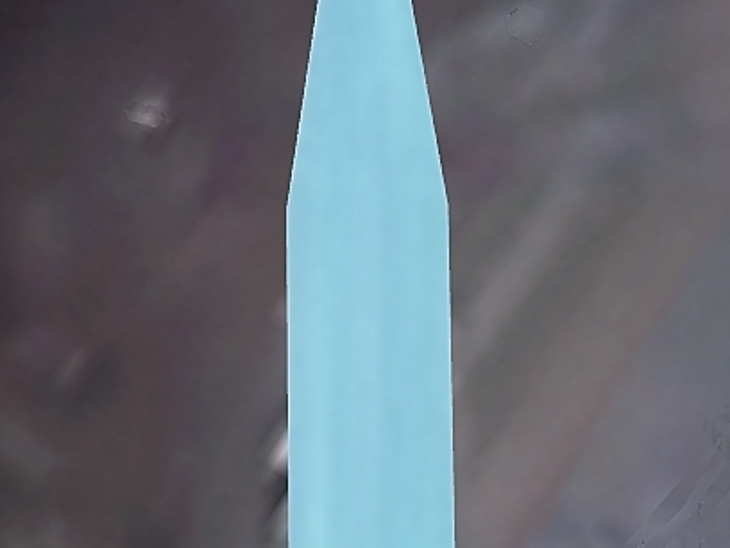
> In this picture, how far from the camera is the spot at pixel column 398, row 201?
92 mm
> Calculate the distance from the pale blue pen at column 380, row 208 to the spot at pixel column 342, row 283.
4 mm
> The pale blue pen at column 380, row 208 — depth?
92 mm
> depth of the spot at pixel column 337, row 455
92 mm
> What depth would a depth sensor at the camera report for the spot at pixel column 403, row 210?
92 mm
